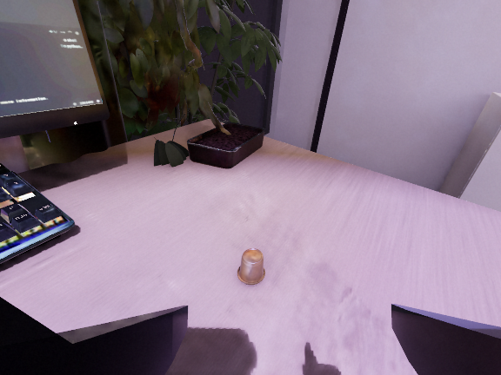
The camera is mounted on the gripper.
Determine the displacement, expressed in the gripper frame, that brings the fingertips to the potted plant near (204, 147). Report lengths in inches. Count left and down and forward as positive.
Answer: 5.8, -6.4, 13.0
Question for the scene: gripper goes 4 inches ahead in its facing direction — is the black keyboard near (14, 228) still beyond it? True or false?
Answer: true
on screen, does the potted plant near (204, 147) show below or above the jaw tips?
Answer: above
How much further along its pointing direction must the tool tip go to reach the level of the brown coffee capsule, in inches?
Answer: 5.8
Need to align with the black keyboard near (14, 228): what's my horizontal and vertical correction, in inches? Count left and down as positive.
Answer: 10.9, -1.1
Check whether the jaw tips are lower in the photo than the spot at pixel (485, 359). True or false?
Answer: false
